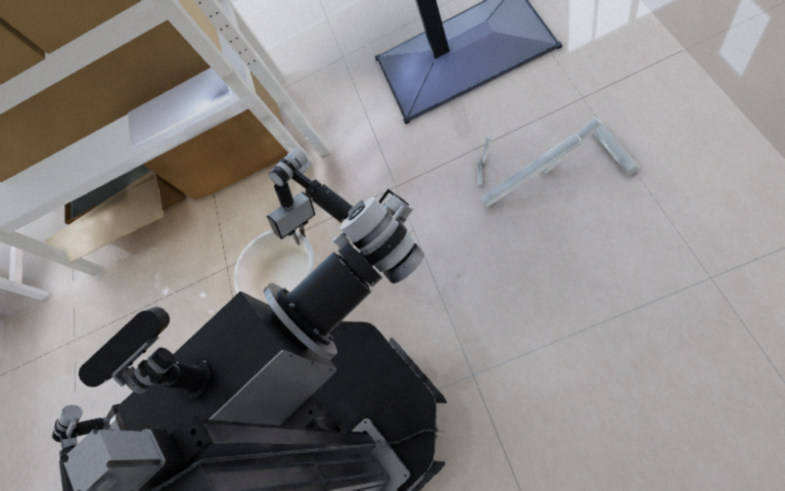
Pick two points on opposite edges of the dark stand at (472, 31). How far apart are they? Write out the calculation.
True size ≈ 69.8 cm
Edge pixels: (384, 75), (530, 3)
Size in pixels = √((530 − 384)² + (75 − 3)²) = 163 px
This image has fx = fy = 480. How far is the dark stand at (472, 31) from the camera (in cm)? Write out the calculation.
Depth = focal length × true size / size in pixels = 480 × 69.8 / 163 = 205.5 cm
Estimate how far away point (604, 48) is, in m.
1.92
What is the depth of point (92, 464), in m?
0.56
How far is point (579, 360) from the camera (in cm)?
152.7
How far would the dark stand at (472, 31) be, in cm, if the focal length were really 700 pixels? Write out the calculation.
Depth = focal length × true size / size in pixels = 700 × 69.8 / 163 = 299.8 cm
